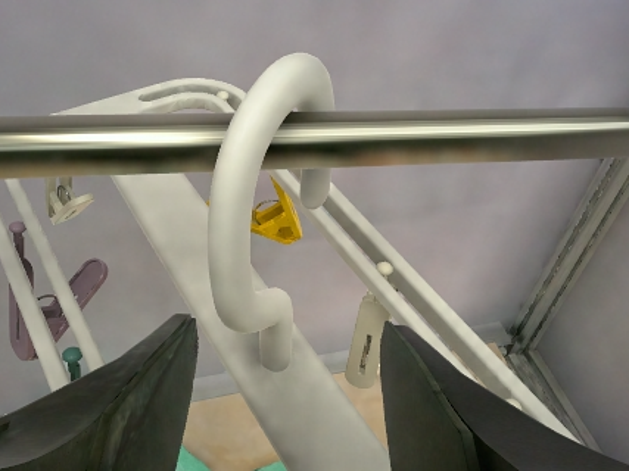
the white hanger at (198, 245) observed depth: 21.9cm
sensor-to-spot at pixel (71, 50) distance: 40.6cm
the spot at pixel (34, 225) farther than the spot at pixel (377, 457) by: 5.3cm
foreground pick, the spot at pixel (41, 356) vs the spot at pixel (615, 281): the spot at pixel (41, 356)
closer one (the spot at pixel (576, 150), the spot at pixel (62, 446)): the spot at pixel (62, 446)
